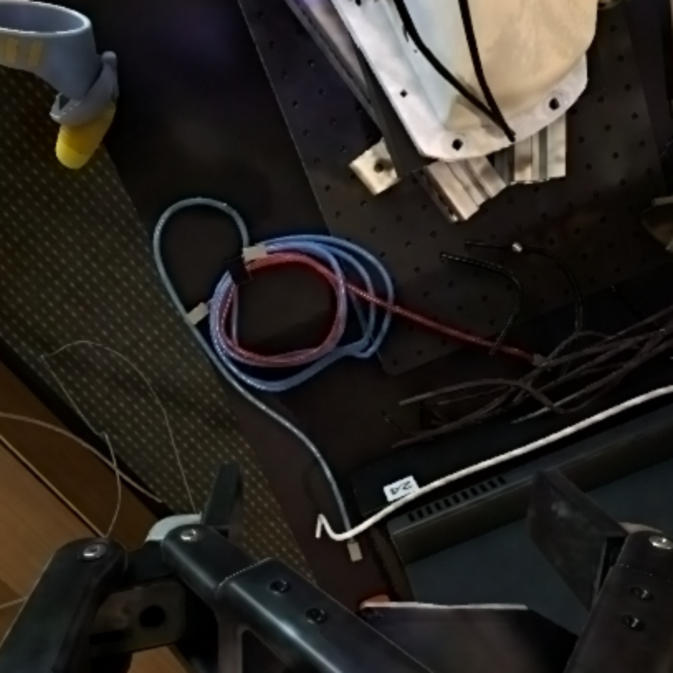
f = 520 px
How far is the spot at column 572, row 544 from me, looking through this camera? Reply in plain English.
Close to 0.133 meters.

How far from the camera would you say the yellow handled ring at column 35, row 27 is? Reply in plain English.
That's 0.423 meters.

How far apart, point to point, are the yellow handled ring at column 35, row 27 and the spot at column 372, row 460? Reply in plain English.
Just about 0.495 meters.

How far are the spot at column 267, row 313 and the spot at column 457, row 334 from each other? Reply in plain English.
approx 0.186 meters

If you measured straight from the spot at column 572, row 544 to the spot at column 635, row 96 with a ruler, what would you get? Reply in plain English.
0.498 meters

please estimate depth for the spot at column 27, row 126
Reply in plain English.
1.095 meters.

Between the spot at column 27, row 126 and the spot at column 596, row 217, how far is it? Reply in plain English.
roughly 1.131 meters

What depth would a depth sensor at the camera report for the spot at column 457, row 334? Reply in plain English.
Roughly 0.511 meters from the viewpoint.

